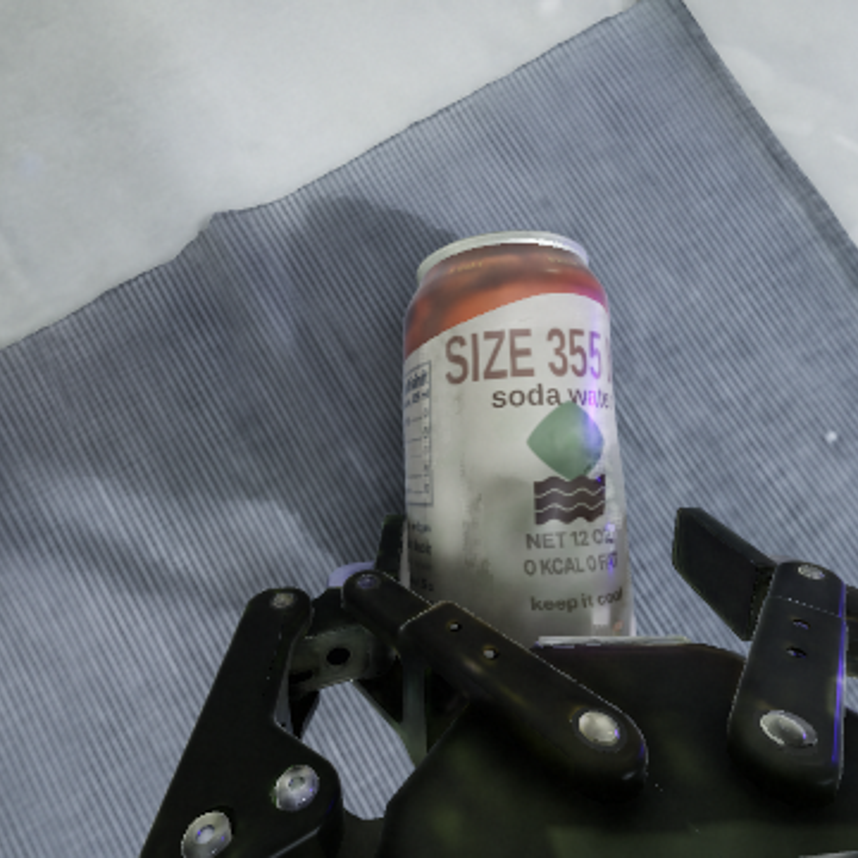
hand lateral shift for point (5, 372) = 20 centimetres to the left
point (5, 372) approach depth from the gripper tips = 2 centimetres
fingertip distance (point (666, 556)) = 6 centimetres
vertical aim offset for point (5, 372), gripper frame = 5 centimetres up
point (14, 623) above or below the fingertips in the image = below
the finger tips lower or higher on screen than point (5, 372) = lower
